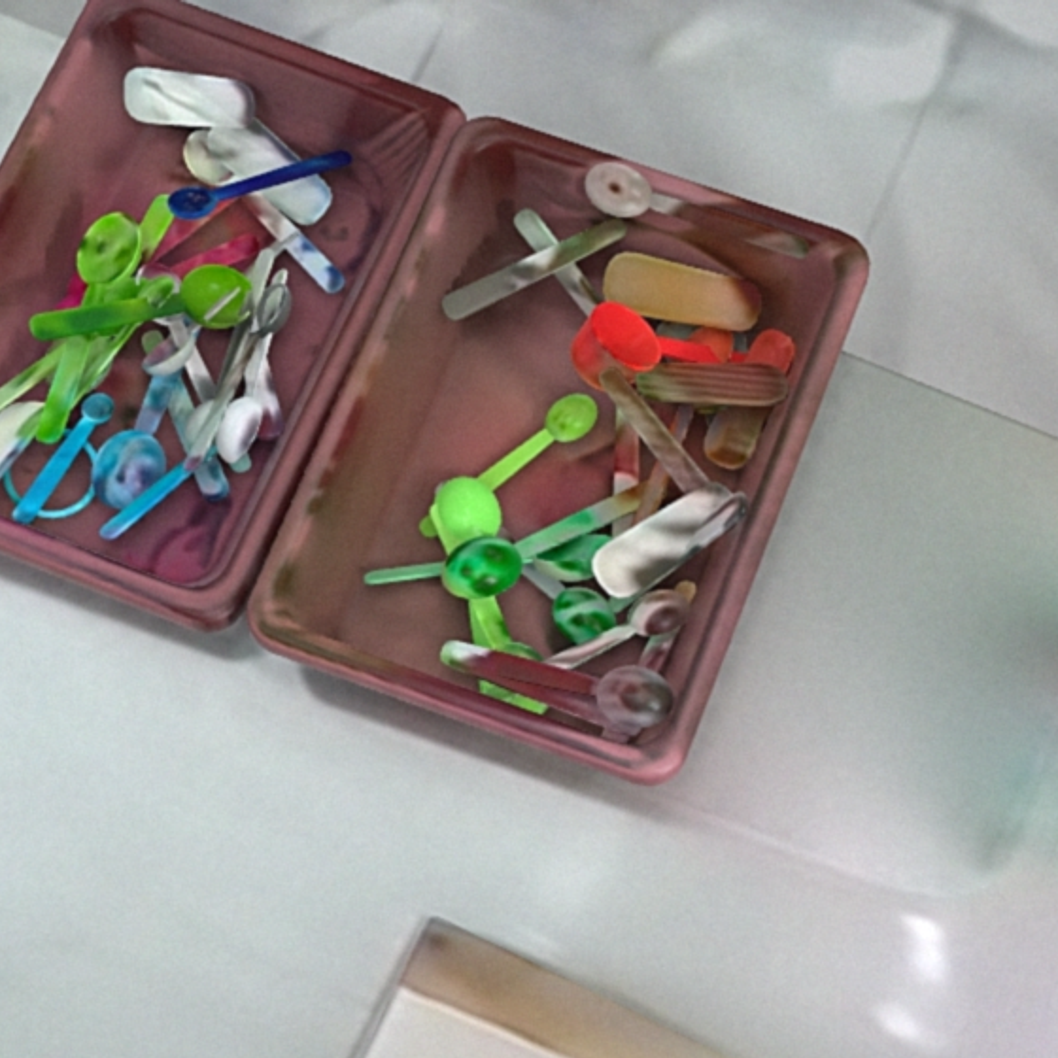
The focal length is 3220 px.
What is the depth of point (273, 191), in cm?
182.7
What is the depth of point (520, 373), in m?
1.796
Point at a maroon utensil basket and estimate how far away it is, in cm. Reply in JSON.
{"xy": [543, 290], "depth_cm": 181.5}
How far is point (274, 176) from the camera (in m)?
1.791
